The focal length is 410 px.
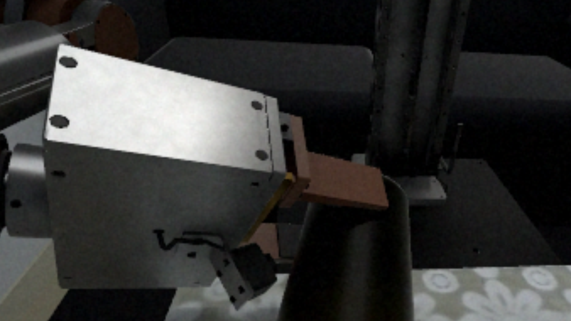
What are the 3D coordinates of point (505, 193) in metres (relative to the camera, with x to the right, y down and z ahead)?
(0.459, 0.064, 0.780)

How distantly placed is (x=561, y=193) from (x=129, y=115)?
56.05 inches

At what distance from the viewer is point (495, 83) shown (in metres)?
1.22

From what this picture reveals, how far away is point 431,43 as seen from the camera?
0.70 m

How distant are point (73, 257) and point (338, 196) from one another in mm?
135

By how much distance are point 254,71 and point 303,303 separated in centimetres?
112.5

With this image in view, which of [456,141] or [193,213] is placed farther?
[456,141]

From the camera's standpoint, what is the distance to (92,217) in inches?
7.67

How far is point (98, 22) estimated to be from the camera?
423mm

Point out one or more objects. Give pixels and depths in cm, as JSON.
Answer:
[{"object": "black cup", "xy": [352, 320], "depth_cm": 18.8}]

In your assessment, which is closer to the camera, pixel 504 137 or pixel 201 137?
pixel 201 137

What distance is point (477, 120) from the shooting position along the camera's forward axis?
3.600 feet

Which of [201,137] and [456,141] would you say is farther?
[456,141]

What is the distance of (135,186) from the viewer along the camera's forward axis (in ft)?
0.58

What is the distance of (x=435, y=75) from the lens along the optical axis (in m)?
0.72

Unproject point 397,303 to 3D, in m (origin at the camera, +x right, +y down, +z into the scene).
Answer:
(0.060, 0.074, 0.201)

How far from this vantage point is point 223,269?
0.22m

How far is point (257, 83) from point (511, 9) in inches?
41.44
